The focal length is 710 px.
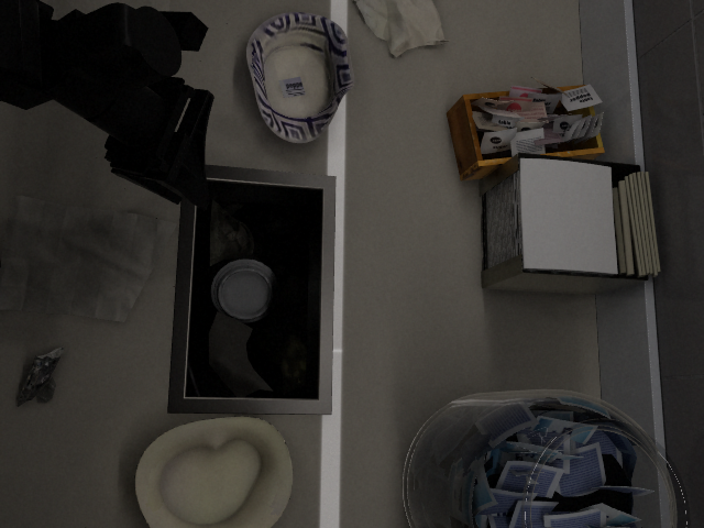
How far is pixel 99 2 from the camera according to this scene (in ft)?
2.780

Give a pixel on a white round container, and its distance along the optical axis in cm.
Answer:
(257, 284), 100.2 cm

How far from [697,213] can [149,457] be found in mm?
642

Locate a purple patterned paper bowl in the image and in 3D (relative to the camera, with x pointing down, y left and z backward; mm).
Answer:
(289, 119), at (-177, 76, -867)

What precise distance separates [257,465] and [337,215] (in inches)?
12.15

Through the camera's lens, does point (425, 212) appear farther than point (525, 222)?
Yes

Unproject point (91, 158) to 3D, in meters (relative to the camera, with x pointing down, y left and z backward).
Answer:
(-0.121, 0.298, -0.812)

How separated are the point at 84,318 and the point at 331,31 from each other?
0.451m

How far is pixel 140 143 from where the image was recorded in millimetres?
665

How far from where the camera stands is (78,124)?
32.14 inches

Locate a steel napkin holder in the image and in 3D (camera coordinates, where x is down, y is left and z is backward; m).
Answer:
[606,205], at (-0.069, -0.300, -0.834)

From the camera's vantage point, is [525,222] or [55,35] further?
[525,222]

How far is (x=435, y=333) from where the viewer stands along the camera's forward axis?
2.856 feet

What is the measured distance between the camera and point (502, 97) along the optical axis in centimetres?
87.3

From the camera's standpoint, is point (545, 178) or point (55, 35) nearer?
point (55, 35)

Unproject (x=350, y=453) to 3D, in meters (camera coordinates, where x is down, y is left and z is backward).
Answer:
(0.219, 0.002, -0.817)

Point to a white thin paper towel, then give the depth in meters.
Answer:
(97, 279), 0.785 meters

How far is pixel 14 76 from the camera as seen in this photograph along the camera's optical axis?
1.757ft

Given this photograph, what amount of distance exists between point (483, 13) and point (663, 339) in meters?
0.495

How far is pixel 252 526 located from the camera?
0.746m

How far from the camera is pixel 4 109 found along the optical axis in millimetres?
800
